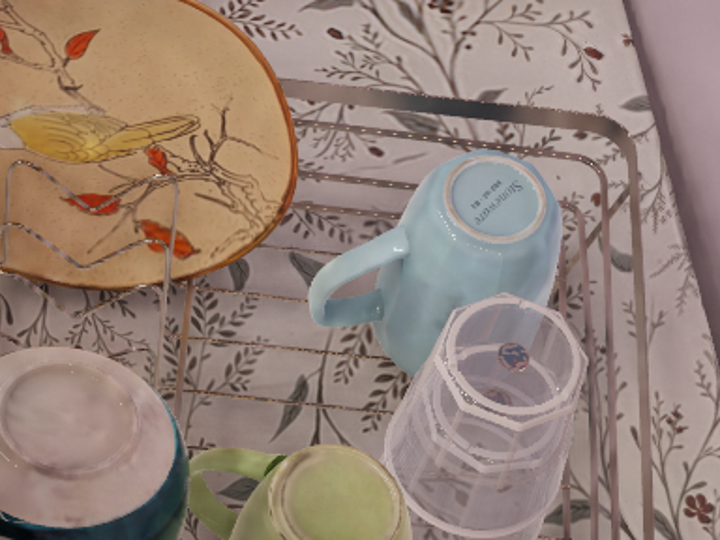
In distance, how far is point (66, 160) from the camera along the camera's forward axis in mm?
950

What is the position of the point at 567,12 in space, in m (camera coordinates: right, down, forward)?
(0.122, -0.152, 1.157)

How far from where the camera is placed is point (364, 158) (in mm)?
1079

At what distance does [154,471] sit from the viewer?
30.92 inches

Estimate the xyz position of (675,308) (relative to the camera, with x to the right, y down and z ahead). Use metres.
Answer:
(0.169, 0.021, 1.052)

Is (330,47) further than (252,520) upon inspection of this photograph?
Yes

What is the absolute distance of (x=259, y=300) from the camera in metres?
1.02

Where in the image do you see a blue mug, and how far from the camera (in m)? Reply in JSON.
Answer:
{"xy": [464, 210], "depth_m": 0.897}

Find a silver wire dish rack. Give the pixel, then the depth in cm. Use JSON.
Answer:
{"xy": [499, 111], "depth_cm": 97.0}

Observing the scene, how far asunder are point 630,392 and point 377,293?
5.93 inches

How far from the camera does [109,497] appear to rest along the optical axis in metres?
0.77

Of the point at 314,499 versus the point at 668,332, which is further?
the point at 668,332

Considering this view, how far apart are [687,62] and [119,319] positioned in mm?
350

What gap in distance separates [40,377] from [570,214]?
0.38 metres

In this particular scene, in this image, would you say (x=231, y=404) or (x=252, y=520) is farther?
(x=231, y=404)

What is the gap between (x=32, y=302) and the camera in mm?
1001

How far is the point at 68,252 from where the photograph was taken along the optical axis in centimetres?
98.6

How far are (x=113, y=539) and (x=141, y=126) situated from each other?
0.24 meters

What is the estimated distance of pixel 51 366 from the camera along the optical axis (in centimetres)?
79.8
